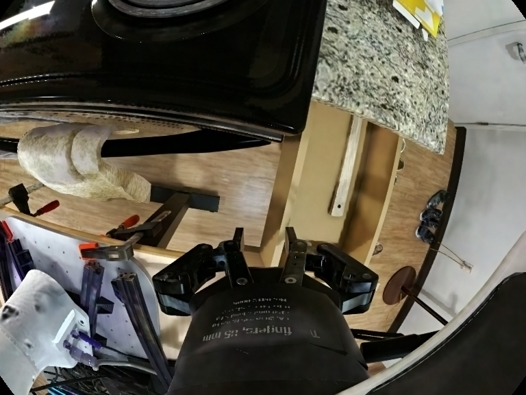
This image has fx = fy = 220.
(1) The pale wooden utensil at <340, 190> closer than 100 mm to the fingertips? Write 1 for yes and 0 for no.
Solution: 0
(2) Which is closer to your fingertips, point <32, 226> or point <385, 121>?
Solution: point <385, 121>
(3) Is the gripper to the left of point <251, 254> in the image? Write 1 for yes and 0 for no.
Solution: 0
